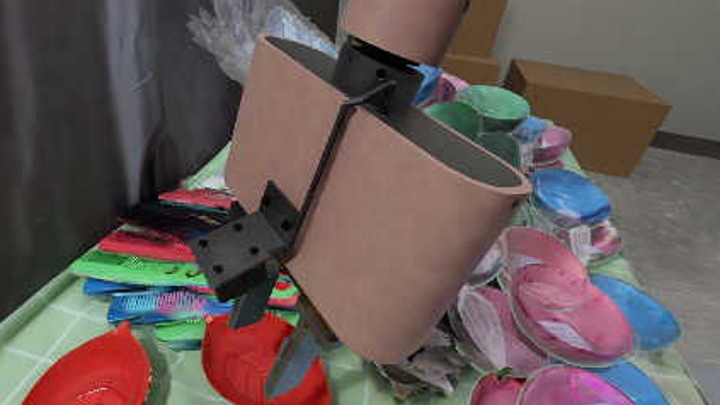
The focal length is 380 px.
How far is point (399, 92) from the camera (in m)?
0.147
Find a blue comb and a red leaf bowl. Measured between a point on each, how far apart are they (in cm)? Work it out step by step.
Blue comb: pixel (102, 290), depth: about 33.8 cm
Red leaf bowl: pixel (62, 400), depth: about 26.1 cm
Gap across the image: about 5.5 cm
Depth gap = 33.8 - 26.1 = 7.7 cm
Distance = sqrt(gap across the image^2 + depth gap^2) = sqrt(5.5^2 + 7.7^2) = 9.5 cm
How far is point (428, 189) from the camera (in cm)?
11.6
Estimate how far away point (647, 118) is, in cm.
135.5
